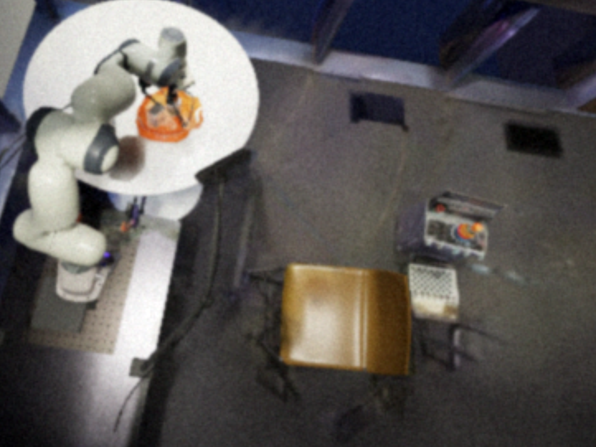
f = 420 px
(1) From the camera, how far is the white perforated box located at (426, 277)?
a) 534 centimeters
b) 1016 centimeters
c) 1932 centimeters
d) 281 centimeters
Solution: d) 281 centimeters
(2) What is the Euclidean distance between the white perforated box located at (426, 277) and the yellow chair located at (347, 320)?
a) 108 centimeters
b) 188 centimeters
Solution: a) 108 centimeters
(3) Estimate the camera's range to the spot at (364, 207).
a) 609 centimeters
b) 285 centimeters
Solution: b) 285 centimeters
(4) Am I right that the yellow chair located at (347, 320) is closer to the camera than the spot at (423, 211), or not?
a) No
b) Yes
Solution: b) Yes
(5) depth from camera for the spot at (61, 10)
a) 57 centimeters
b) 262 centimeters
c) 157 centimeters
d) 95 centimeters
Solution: b) 262 centimeters
